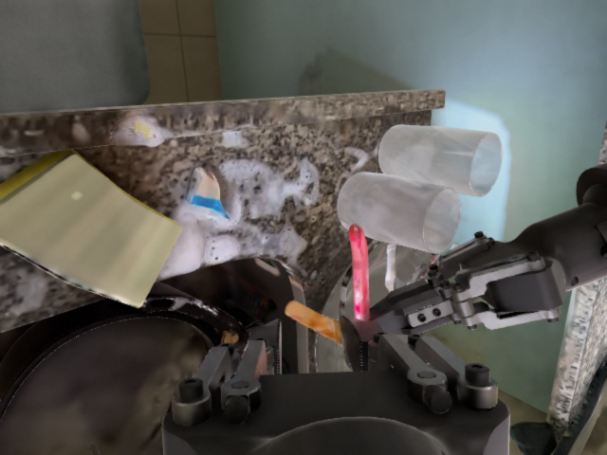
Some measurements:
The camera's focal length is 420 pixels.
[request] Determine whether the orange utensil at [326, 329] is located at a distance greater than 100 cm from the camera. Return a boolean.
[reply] false
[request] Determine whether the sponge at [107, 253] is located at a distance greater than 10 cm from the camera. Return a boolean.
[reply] true
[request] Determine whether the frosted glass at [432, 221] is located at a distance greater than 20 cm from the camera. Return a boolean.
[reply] true
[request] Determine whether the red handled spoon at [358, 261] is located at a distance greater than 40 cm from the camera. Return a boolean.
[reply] false
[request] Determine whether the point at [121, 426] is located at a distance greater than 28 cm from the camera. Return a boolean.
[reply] true
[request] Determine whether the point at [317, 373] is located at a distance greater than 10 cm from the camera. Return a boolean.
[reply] true
